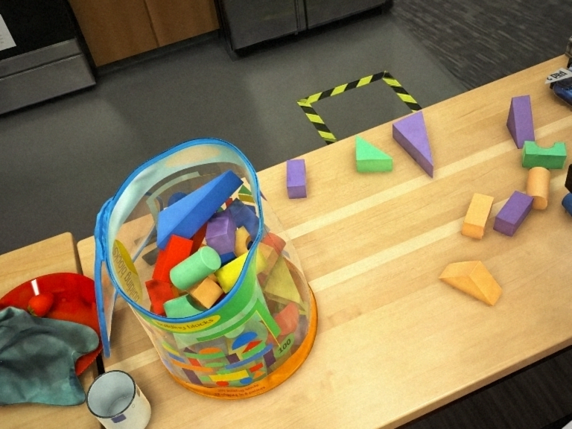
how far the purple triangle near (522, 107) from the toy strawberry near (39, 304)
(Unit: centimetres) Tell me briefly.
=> roughly 101.6 centimeters
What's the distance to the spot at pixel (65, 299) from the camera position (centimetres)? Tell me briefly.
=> The camera is 114.8 centimeters from the spot at pixel (65, 299).
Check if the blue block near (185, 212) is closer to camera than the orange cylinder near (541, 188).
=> yep
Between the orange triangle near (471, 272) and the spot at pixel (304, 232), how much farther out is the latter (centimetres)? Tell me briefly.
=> by 16.9 centimeters
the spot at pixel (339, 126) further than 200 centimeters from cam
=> yep
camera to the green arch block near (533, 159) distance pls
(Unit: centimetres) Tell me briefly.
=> Looks like 119.6 centimeters.
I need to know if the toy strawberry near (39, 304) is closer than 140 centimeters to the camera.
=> yep
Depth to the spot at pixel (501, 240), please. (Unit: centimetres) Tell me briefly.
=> Roughly 111.1 centimeters from the viewpoint.
